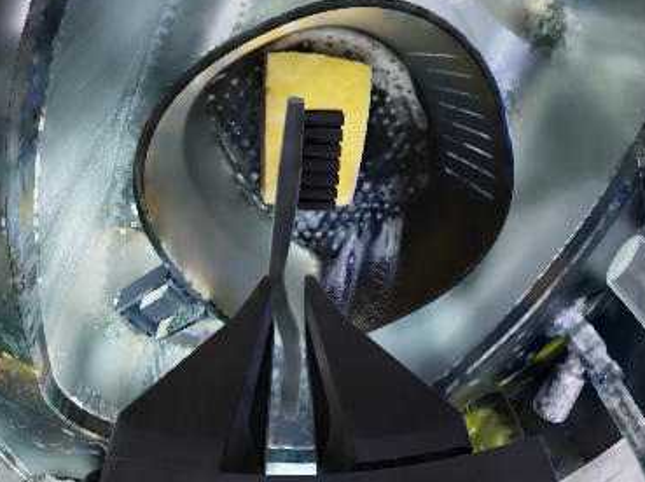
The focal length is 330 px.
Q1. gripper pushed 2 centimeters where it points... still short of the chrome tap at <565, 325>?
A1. yep

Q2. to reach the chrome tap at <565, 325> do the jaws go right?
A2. yep

